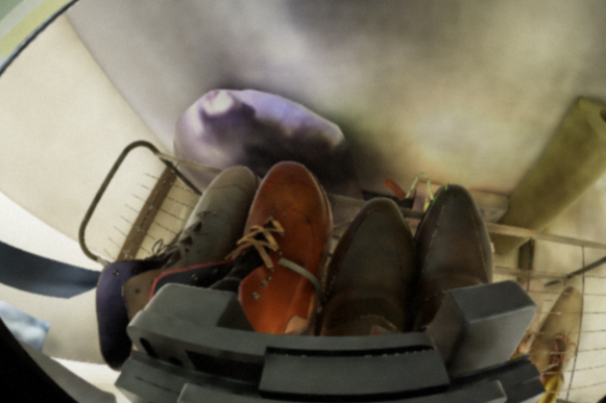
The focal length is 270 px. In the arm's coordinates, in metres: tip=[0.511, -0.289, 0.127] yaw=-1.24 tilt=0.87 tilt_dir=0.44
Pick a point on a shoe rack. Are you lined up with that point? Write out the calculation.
Shoe rack: at (547, 237)
Where the gripper would land if it went straight down: (351, 329)
Offset right in the picture ≈ 0.286 m
Offset up in the picture ≈ 0.085 m
Picture right, in the arm's axes = (cos(yaw), sin(yaw)) = (cos(-1.24), sin(-1.24)) = (0.325, -0.946)
Picture up, in the arm's axes = (-sin(yaw), cos(yaw)) = (0.946, 0.325)
Move = offset right × picture right + offset up × picture up = 0.286 × (0.325, -0.946) + 0.085 × (0.946, 0.325) = (0.173, -0.243) m
Target = tip + move = (0.511, -0.289) + (0.173, -0.243) = (0.684, -0.532) m
Distance to move = √(0.173² + (-0.243)²) = 0.298 m
Lined up (within 0.02 m)? 0.298 ≥ 0.02, so no
